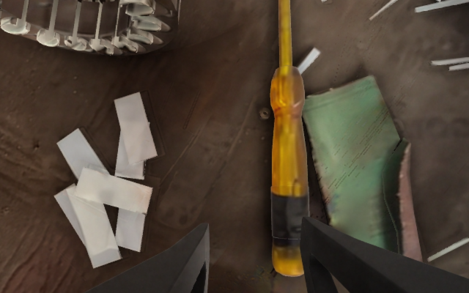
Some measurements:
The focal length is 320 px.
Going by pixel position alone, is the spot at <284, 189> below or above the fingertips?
In the picture, the spot at <284, 189> is above the fingertips.
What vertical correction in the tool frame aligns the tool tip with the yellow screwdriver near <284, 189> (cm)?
That's 0.5 cm up, gripper frame.
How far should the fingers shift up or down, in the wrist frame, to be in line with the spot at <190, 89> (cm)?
You need 4.4 cm up.
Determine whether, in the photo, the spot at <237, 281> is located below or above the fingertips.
In the photo, the spot at <237, 281> is below the fingertips.
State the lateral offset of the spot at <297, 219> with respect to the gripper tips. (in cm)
Estimate: 2.1 cm to the right.
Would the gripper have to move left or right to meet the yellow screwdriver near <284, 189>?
Easy: right.
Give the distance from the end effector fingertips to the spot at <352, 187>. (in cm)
It measures 6.5 cm.
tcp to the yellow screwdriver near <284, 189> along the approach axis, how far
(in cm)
About 2.8 cm.
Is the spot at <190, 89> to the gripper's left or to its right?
The answer is left.
